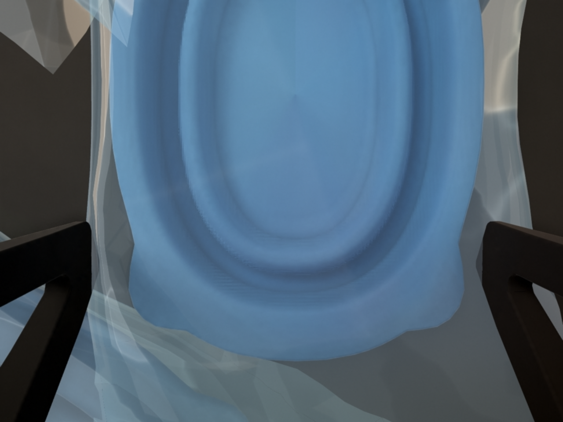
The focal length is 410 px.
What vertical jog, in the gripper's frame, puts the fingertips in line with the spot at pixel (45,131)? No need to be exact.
Up: 2 cm.

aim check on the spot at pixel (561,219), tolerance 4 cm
No.

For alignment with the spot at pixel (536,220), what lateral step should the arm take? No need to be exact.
Right: 7 cm.

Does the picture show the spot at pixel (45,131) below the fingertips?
No.

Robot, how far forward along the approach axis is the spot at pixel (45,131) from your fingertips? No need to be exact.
Approximately 3 cm.

